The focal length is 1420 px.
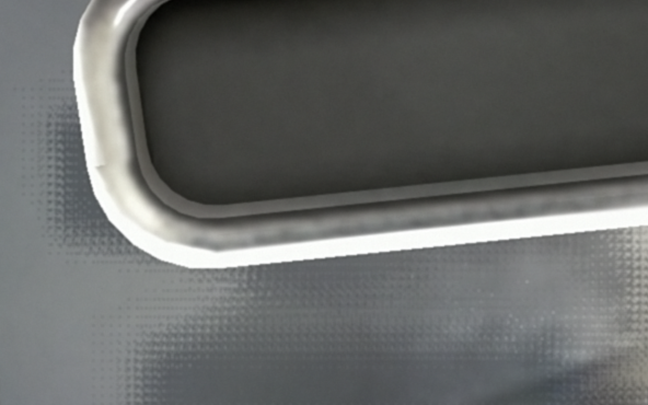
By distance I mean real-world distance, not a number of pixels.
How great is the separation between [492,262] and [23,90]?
0.185 ft

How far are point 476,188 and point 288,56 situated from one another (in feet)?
0.098

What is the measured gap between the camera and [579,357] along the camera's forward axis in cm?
16.5

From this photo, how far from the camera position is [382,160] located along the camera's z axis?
0.594 feet

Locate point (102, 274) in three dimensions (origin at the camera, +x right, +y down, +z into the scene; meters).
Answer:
(-0.025, 0.008, 0.163)

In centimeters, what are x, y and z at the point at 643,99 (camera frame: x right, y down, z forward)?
(4.0, -1.3, 18.0)

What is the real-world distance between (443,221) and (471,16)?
0.030 metres

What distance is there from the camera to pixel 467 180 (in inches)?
6.93

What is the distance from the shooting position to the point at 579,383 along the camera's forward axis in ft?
0.543

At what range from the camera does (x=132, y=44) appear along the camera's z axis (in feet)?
0.556

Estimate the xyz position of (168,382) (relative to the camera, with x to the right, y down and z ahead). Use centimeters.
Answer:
(-1.8, 2.1, 16.5)

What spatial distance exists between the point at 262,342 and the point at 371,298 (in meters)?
0.014

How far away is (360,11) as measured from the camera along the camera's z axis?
0.178m

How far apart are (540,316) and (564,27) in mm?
38

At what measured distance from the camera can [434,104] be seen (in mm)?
180

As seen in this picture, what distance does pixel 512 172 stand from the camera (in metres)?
0.181

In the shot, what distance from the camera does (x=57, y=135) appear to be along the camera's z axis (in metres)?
0.160
